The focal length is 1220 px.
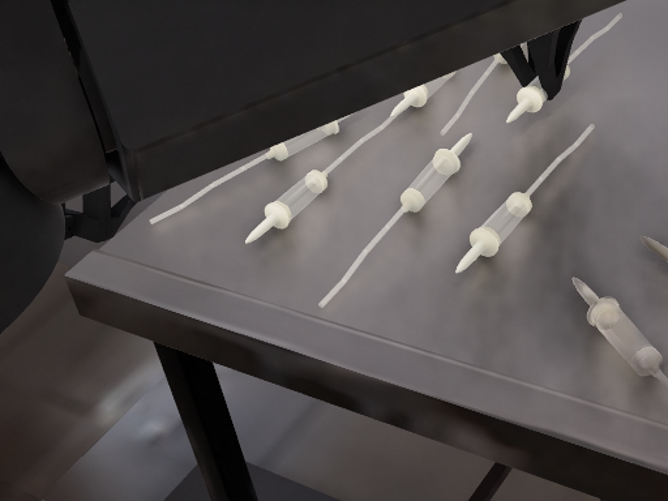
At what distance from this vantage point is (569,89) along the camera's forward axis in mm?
808

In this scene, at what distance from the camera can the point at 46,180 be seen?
0.320 meters

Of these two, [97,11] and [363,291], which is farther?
[363,291]

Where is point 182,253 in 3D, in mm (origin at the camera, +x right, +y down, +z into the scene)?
(-92, 2, 736)

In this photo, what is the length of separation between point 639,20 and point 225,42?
61.6 cm

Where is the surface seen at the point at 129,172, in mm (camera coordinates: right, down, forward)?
(-54, -21, 324)

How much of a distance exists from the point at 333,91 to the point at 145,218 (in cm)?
45.5

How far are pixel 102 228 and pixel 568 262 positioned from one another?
1.388ft

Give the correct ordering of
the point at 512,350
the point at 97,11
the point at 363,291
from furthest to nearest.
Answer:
the point at 363,291, the point at 512,350, the point at 97,11

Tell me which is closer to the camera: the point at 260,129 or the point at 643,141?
the point at 260,129

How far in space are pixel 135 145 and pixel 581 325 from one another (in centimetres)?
36.2

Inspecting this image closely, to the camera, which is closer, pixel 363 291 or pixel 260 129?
pixel 260 129

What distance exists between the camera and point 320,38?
32.1 centimetres

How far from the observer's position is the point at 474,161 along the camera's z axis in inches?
29.90

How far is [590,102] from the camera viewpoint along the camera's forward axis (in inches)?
31.10

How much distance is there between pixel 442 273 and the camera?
0.675 m

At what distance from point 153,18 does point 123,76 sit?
1.6cm

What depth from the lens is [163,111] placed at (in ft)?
1.022

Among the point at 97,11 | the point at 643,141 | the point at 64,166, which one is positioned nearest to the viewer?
the point at 97,11

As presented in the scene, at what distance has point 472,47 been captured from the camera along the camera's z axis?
13.92 inches

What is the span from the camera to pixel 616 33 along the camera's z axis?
2.812 feet

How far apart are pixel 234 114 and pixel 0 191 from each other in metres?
0.063

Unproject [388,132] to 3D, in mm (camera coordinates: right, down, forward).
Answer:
(36, -78, 805)
